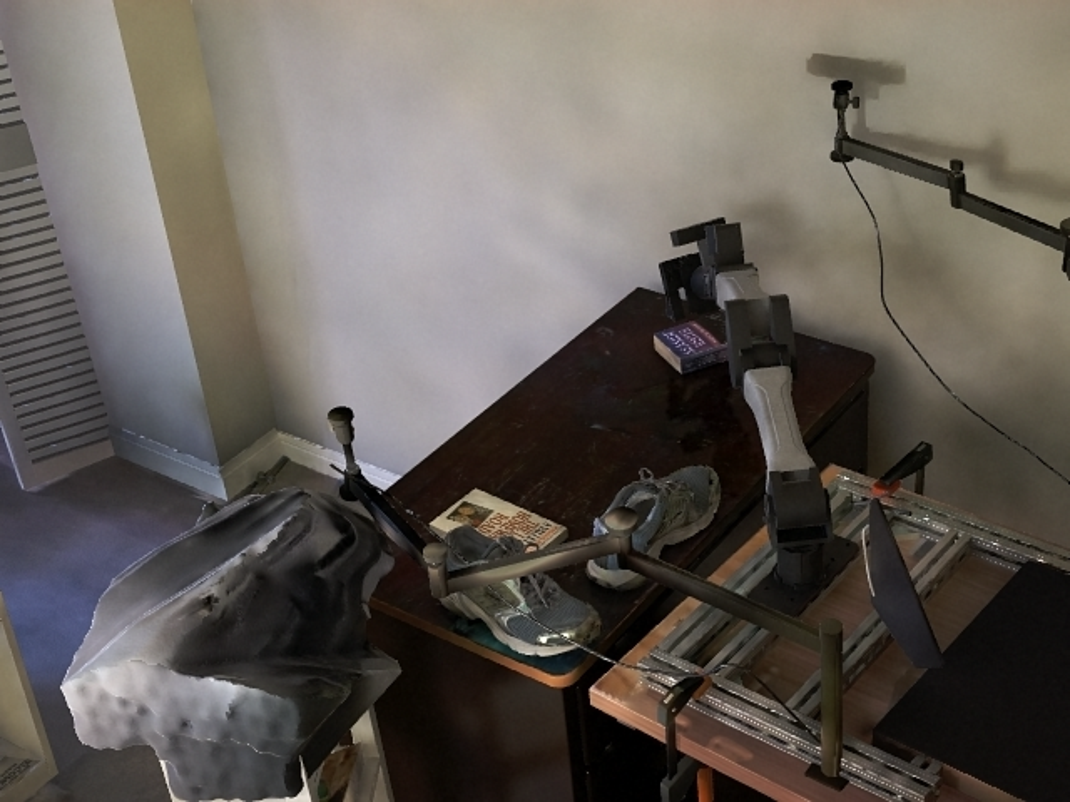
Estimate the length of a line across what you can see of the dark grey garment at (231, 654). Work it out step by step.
Physical size: about 40.7 cm
Opposite edges: (153, 748), (357, 505)
Size in the image = sqrt((357 - 153)^2 + (748 - 505)^2) = 317 px
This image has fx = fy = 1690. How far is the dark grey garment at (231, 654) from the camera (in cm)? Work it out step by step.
Depth = focal length * physical size / size in the image = 1690 * 40.7 / 317 = 217.0 cm
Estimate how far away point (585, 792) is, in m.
2.37
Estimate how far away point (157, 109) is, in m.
3.45
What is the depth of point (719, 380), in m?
2.77
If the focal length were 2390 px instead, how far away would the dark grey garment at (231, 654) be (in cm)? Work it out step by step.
Depth = focal length * physical size / size in the image = 2390 * 40.7 / 317 = 306.9 cm
